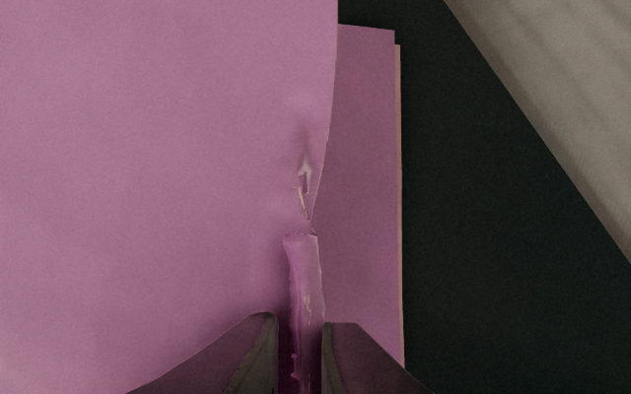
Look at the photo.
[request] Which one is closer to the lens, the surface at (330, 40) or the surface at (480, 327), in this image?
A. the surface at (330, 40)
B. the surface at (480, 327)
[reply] A
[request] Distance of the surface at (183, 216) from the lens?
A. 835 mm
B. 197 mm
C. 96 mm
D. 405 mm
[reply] C
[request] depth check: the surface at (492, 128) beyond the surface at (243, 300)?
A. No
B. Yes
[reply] B
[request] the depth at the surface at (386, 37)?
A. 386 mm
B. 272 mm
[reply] B
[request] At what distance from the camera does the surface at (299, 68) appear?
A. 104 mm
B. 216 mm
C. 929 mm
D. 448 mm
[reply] A
